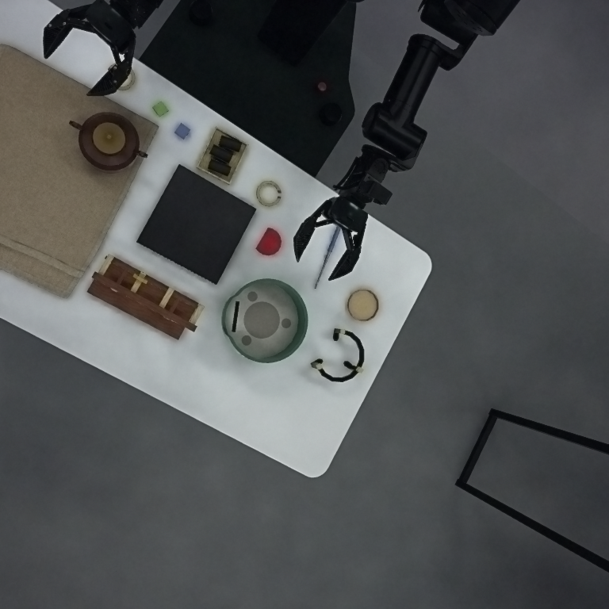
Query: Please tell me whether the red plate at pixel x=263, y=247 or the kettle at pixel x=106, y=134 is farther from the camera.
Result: The red plate
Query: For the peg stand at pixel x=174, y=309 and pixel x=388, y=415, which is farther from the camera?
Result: Pixel x=388, y=415
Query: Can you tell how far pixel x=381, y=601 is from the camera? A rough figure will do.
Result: 2.3 m
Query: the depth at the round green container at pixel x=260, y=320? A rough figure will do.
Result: 1.3 m
